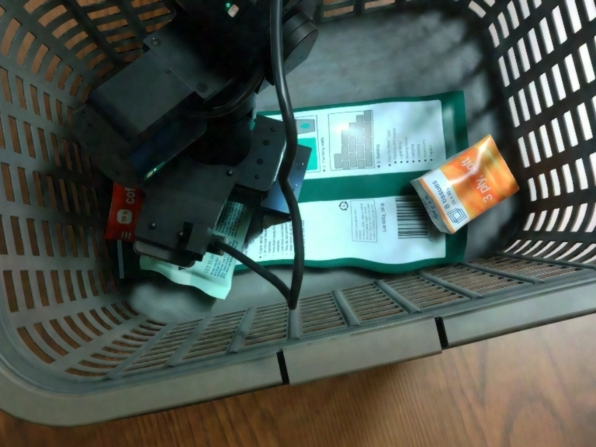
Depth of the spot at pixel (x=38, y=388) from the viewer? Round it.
Approximately 17 in.

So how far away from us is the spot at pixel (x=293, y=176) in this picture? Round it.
About 23 in.

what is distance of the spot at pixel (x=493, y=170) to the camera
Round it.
It's roughly 25 in from the lens.

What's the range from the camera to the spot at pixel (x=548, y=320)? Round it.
It's roughly 17 in from the lens.

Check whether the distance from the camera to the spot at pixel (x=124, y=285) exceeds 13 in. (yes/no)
yes

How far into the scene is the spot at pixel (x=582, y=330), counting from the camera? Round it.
Close to 27 in.

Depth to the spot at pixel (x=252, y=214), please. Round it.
It's roughly 26 in from the lens.

